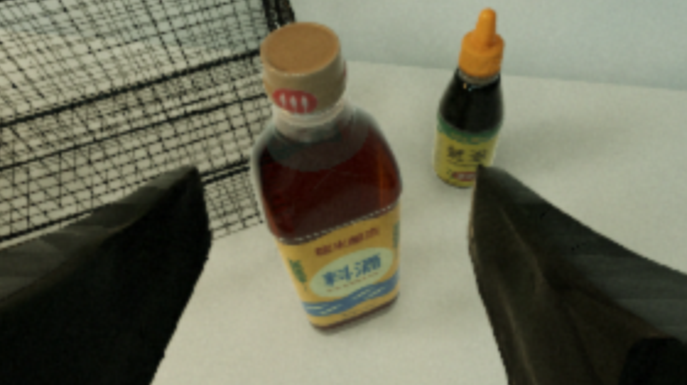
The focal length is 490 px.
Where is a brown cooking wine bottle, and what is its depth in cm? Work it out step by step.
Location: (342, 207)
Opposite edges: (257, 203), (389, 146)
Size in pixels = sqrt((389 - 257)**2 + (203 - 146)**2) = 144 px
Real size ~ 7.0 cm
Distance from the camera = focal length * real size / size in pixels = 490 * 7.0 / 144 = 23.8 cm
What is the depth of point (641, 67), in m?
0.505
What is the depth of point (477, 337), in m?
0.372
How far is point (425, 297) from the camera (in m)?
0.392
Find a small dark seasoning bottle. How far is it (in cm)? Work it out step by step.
Location: (479, 131)
Opposite edges: (434, 125), (500, 132)
Size in pixels = sqrt((500 - 434)**2 + (132 - 125)**2) = 66 px
Real size ~ 5.3 cm
Distance from the camera = focal length * real size / size in pixels = 490 * 5.3 / 66 = 39.3 cm
